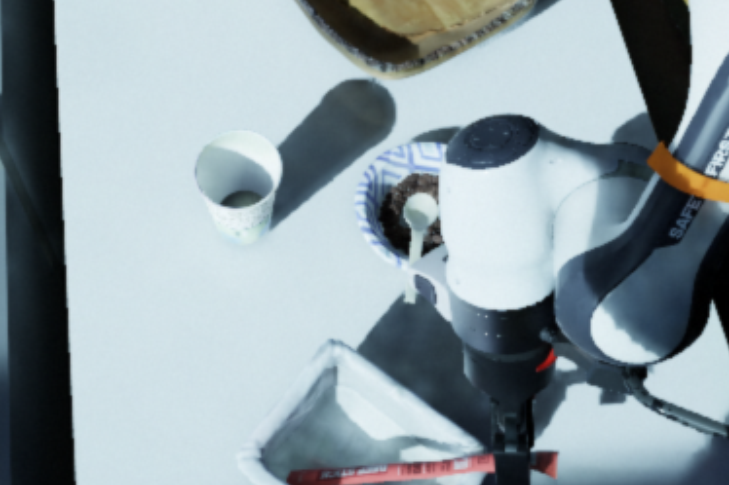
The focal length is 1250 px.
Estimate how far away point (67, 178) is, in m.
1.374
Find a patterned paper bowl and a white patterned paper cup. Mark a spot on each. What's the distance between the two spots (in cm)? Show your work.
Patterned paper bowl: pixel (373, 191), depth ≈ 131.6 cm
White patterned paper cup: pixel (246, 203), depth ≈ 133.7 cm
Difference in the image plane ≈ 13.4 cm
Depth difference = 133.7 - 131.6 = 2.1 cm
Distance = sqrt(difference in the image plane^2 + depth difference^2) = sqrt(13.4^2 + 2.1^2) = 13.6 cm
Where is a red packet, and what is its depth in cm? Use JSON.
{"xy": [464, 464], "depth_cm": 109.0}
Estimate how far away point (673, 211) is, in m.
0.799
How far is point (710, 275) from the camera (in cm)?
81.6
